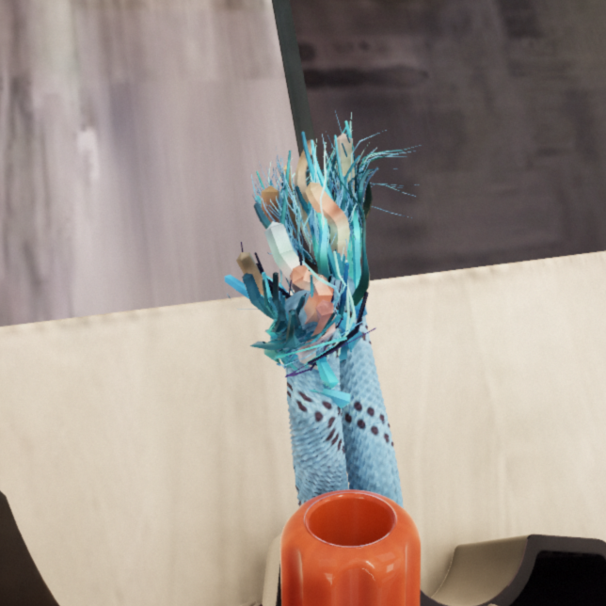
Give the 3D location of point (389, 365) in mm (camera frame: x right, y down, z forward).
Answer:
(32, 23, 251)

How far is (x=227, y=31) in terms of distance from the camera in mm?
1216

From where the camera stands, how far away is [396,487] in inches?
6.57

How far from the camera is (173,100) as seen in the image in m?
1.167

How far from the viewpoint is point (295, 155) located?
1194mm

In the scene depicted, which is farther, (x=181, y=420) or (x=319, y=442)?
(x=181, y=420)

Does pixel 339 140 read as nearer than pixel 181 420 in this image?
Yes

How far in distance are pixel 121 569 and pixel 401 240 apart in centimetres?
102.9

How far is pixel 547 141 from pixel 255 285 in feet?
4.309

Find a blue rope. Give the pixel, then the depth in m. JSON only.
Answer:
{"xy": [317, 396], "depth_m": 0.152}

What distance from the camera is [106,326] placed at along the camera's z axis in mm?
233

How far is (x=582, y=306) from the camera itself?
273 mm

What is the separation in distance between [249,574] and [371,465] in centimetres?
8.4

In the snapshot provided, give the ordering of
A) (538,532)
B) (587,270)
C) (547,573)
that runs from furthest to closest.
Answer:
(587,270), (538,532), (547,573)

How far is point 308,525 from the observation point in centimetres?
14.5

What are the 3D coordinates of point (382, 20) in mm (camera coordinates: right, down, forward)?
(157, -562, 1294)

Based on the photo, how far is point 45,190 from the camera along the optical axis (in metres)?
1.091

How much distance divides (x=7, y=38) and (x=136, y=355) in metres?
1.096
